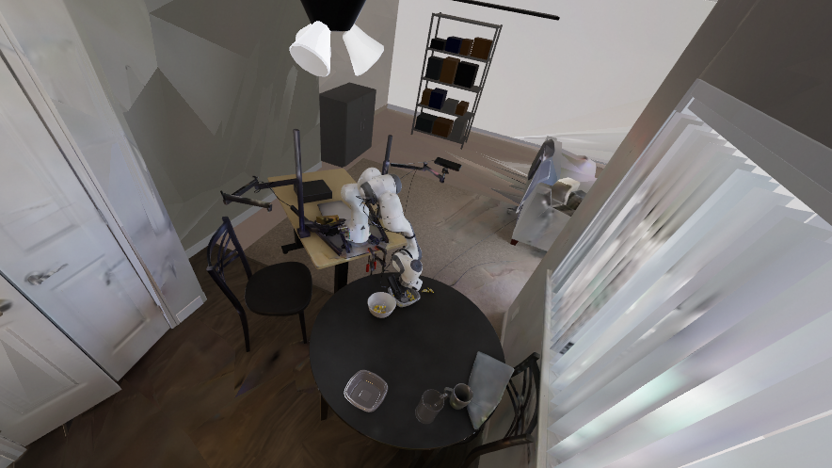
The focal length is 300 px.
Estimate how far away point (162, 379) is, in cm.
206.6
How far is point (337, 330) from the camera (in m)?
1.647
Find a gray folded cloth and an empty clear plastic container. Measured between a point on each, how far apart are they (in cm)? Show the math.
Gray folded cloth: pixel (497, 377), depth ≈ 155.6 cm
Empty clear plastic container: pixel (364, 394), depth ≈ 141.9 cm
Gap in the image plane ≈ 67.0 cm
Depth gap = 155.6 − 141.9 = 13.7 cm
Distance = √(gap in the image plane² + depth gap²) = √(67.0² + 13.7²) = 68.4 cm
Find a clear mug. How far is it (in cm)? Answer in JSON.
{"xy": [423, 413], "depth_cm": 130.8}
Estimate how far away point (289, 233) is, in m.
3.334
